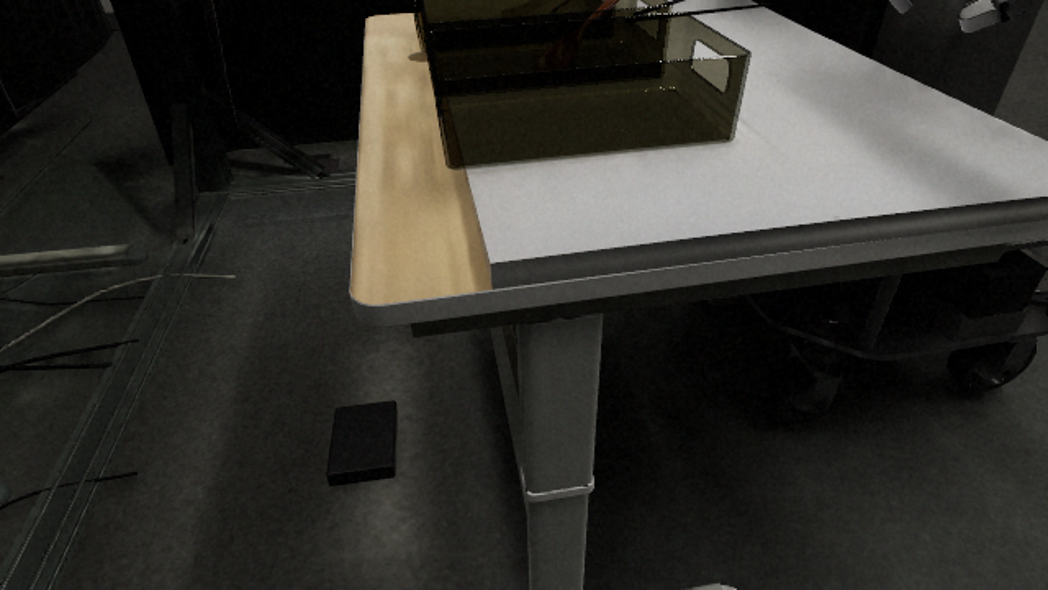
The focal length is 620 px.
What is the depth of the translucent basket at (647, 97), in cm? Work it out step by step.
Actual size ≈ 25.5 cm
Edge pixels: (435, 101), (747, 70)
Size in the image = √((747 − 435)² + (101 − 70)²) = 314 px
Distance = focal length × actual size ÷ size in the image = 620 × 25.5 ÷ 314 = 50.4 cm
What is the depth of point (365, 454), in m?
1.048
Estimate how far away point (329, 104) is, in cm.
199.1
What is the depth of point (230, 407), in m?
1.178
